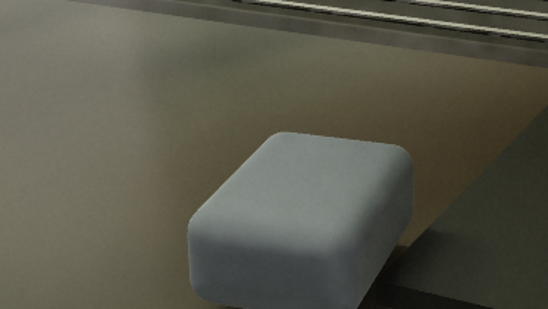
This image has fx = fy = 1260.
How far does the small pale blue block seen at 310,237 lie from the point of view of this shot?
311 millimeters

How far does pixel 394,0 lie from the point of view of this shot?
604 millimeters

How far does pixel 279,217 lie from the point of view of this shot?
318 millimeters

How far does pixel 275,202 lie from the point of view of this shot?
326 millimeters

